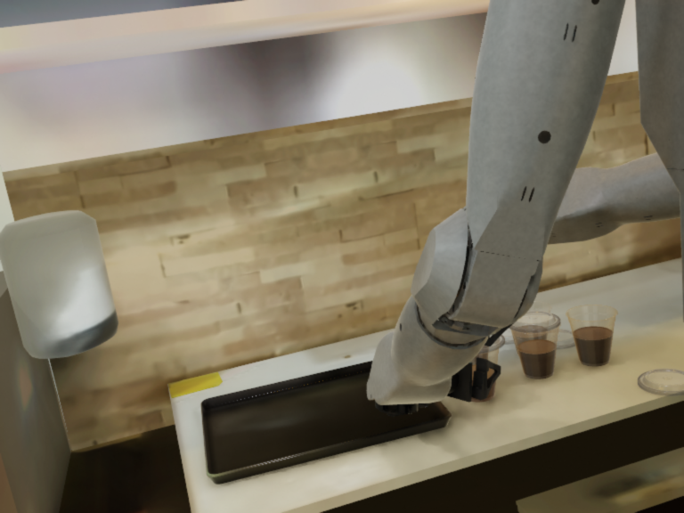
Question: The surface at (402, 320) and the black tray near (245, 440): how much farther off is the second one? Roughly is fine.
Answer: Roughly 14 in.

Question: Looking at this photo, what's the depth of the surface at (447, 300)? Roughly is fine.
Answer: Roughly 26 in.

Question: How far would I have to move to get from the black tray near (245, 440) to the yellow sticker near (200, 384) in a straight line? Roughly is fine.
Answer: Roughly 12 in.

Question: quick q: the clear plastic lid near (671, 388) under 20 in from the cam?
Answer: Nope.

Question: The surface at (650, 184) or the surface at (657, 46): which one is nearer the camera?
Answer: The surface at (657, 46).

